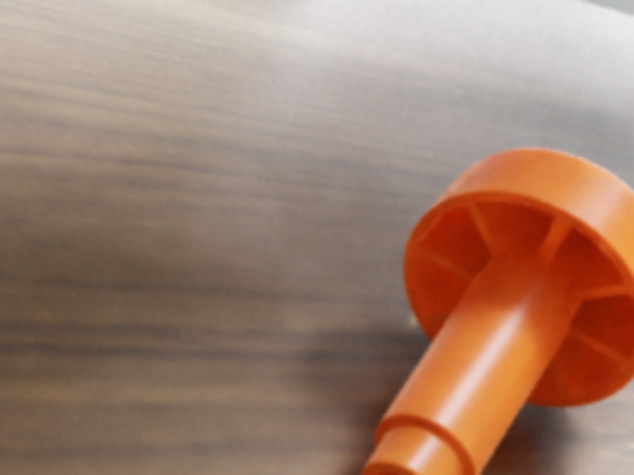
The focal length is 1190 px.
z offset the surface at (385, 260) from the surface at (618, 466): 30 mm.
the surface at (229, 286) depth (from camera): 161 mm.
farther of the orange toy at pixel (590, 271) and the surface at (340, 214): The surface at (340, 214).
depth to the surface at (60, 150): 178 mm.
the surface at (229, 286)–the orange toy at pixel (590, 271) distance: 48 mm.
